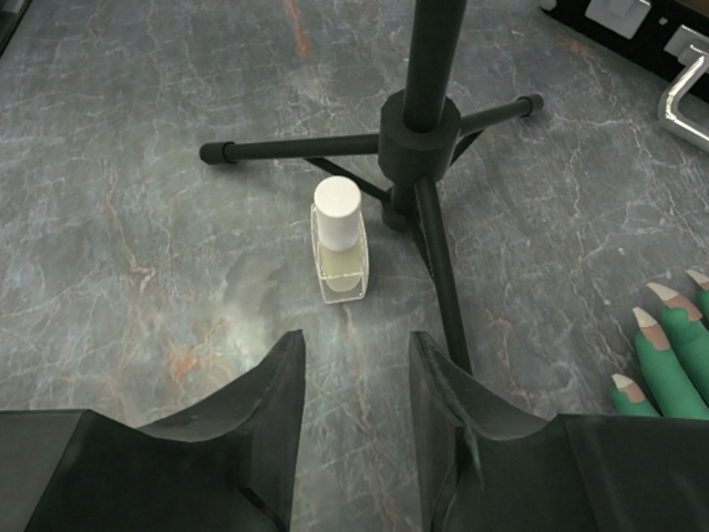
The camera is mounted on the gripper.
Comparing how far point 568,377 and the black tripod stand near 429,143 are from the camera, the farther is point 568,377.
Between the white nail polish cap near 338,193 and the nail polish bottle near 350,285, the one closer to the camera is the white nail polish cap.
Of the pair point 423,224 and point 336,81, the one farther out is point 336,81.
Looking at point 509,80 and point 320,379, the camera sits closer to point 320,379.
